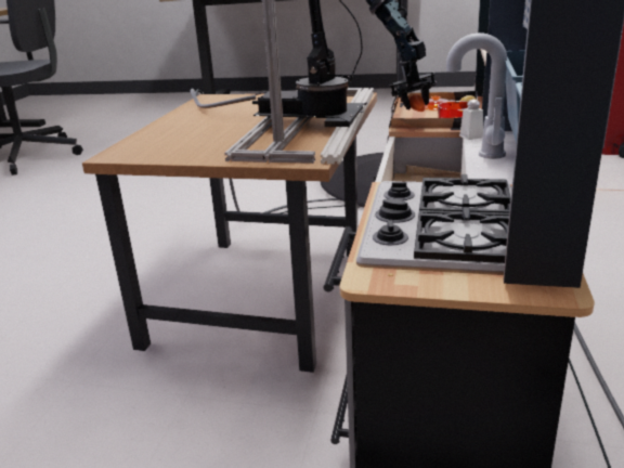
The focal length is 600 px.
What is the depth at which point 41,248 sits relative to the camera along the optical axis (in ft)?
7.019

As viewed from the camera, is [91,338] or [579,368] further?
[91,338]

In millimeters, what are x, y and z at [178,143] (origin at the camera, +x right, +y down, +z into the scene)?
(-318, -215, 1411)

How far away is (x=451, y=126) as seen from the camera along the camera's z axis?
1.354m

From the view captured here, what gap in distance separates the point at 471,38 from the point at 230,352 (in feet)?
3.032

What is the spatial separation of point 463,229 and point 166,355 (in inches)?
37.46

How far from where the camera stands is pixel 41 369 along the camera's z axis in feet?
4.875

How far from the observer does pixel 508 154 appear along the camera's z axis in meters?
1.174

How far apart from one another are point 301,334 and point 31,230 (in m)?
1.424

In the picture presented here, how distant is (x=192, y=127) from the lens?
5.047 ft

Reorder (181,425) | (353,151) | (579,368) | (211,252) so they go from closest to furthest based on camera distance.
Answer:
(181,425)
(579,368)
(353,151)
(211,252)

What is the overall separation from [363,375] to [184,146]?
768 millimetres

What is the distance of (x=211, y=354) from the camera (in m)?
1.515

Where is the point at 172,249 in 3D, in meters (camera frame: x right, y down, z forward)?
(-0.488, 0.055, 2.078)

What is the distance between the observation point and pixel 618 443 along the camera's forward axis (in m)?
1.204

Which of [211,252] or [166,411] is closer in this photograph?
[166,411]

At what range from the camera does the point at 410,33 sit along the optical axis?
4.350 ft

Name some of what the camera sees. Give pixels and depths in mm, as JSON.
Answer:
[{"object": "knob", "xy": [404, 210], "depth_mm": 893}, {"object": "tap spout", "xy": [496, 80], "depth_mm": 1105}, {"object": "white shaker", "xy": [472, 117], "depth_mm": 1254}]
